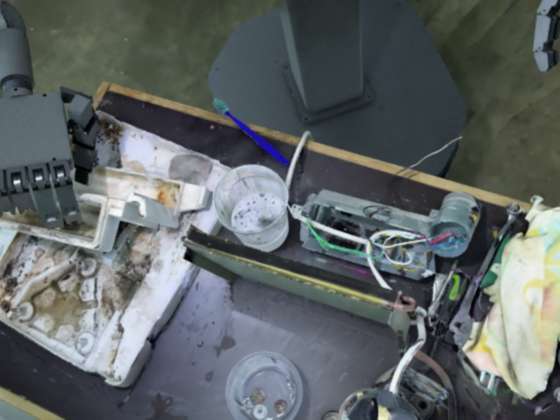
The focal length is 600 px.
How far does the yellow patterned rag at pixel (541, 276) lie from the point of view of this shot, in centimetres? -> 81.5 cm.
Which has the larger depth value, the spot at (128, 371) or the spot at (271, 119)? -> The spot at (271, 119).
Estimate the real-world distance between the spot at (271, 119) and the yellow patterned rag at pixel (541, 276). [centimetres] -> 82.3 cm.
